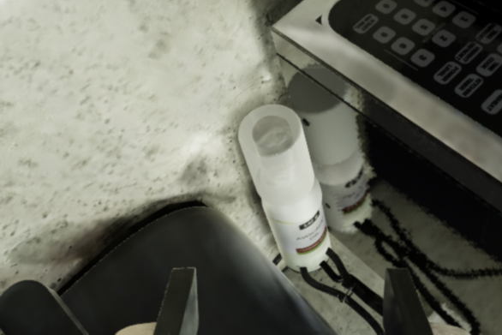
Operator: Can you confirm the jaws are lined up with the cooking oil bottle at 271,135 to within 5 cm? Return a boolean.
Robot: True
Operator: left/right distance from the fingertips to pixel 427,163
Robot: Right by 8 cm
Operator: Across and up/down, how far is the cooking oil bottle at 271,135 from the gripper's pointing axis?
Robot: Left by 1 cm and down by 3 cm
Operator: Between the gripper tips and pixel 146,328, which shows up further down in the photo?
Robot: Pixel 146,328
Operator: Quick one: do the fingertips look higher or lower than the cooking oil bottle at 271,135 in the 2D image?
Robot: Lower
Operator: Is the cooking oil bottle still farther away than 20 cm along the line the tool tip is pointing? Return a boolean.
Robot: True
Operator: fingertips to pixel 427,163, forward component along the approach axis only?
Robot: About 15 cm
